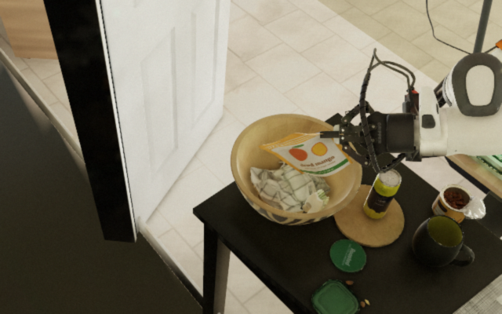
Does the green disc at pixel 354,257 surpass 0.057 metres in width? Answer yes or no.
Yes
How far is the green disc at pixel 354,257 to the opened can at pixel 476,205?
0.34 metres
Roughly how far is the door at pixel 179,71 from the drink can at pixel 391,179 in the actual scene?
0.91 metres
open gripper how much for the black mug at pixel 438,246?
0.11 metres
